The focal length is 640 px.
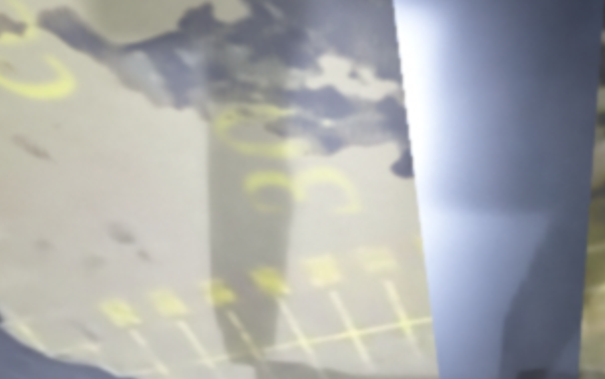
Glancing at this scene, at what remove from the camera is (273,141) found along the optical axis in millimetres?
96

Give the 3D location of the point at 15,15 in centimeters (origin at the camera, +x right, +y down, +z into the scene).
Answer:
(-3.8, -2.4, 8.7)

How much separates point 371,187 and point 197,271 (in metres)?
0.036

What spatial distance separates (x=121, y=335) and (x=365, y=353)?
0.046m

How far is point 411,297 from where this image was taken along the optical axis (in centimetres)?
11.4

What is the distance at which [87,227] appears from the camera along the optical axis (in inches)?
4.39

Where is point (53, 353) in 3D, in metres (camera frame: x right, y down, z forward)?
(-0.048, 0.031, 0.135)

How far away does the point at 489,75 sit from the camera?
0.269 feet

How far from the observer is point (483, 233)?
0.100 m

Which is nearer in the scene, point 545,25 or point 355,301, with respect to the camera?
point 545,25

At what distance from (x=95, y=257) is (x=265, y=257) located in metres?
0.029

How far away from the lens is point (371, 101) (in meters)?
0.089

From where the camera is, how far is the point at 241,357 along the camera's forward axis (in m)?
0.130

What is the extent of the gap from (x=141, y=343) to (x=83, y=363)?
0.57 inches

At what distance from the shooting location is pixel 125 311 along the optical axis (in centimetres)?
12.4

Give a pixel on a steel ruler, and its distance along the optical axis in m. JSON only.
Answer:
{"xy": [497, 97], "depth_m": 0.084}
